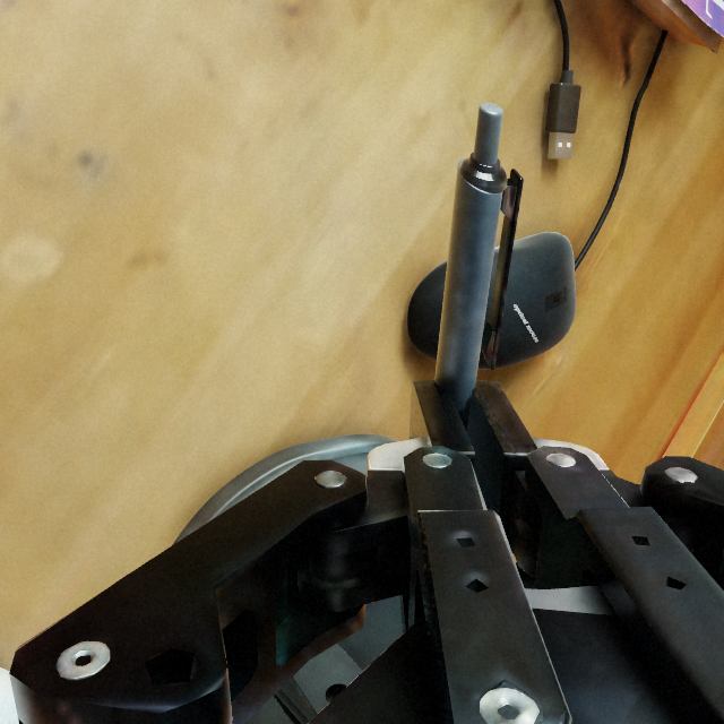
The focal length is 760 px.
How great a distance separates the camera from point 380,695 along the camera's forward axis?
83mm

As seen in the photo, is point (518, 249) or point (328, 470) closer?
point (328, 470)

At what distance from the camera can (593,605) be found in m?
0.097

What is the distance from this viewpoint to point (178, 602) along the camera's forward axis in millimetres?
91

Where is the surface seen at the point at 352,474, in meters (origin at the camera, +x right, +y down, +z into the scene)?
(-0.002, 0.018, 0.122)

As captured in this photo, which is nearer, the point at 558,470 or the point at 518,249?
the point at 558,470

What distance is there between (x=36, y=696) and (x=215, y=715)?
0.061 feet

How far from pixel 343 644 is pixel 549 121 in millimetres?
247

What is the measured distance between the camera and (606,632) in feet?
0.300

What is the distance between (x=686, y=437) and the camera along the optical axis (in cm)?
49.8

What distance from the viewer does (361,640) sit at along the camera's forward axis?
28.1 centimetres

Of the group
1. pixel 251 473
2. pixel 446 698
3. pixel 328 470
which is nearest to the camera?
pixel 446 698

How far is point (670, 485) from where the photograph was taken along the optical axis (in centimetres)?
12.0

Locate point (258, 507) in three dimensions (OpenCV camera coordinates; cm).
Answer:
(-1.5, 2.2, 11.2)

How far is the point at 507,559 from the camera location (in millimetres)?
94

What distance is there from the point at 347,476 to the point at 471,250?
50 millimetres

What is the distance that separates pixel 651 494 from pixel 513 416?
3.4 centimetres
